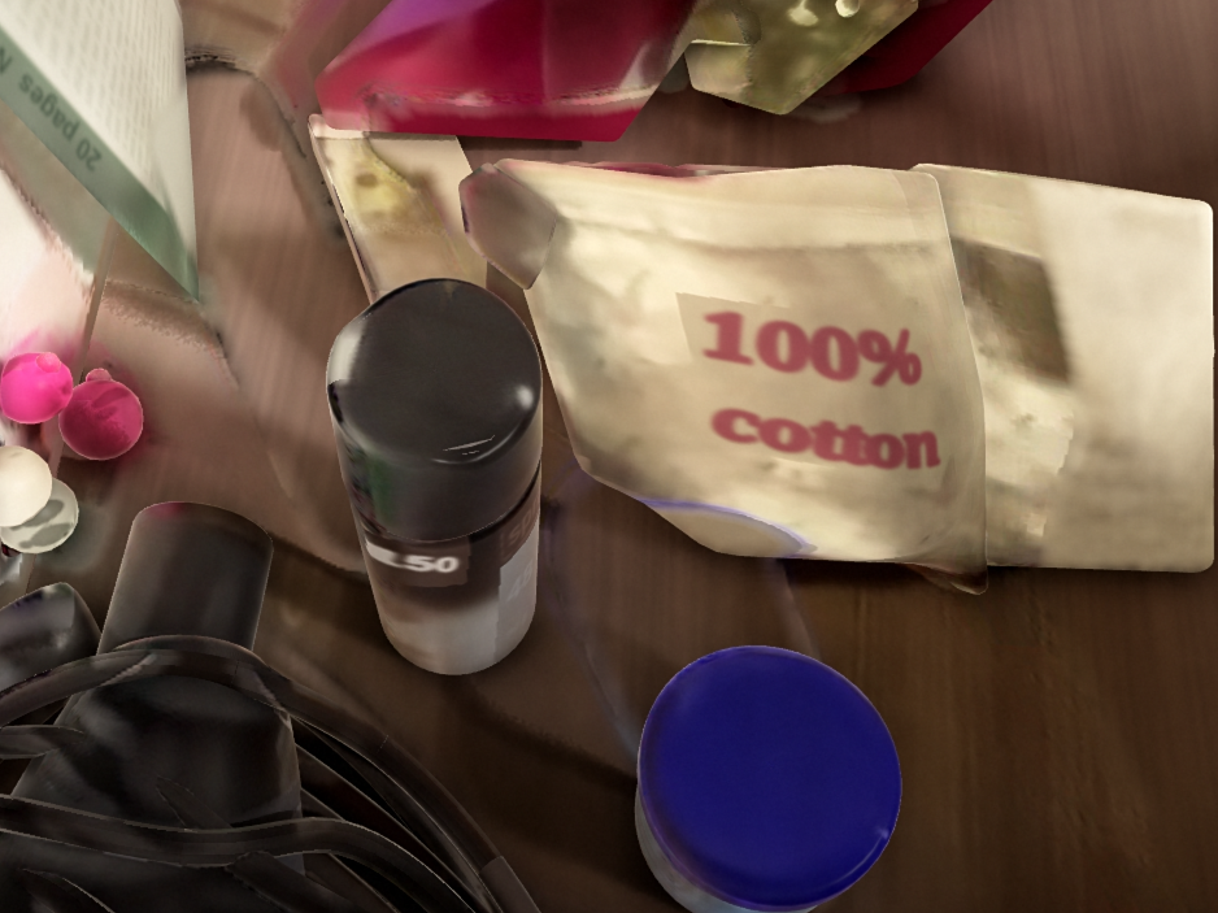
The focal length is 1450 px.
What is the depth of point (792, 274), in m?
0.32
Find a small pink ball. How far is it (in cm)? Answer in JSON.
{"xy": [27, 386], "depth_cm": 38.6}
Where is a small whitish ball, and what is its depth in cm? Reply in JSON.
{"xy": [47, 513], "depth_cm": 39.1}
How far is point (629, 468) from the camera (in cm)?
36.4
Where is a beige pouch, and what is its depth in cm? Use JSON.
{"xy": [730, 288], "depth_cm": 31.8}
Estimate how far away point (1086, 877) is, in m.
0.36
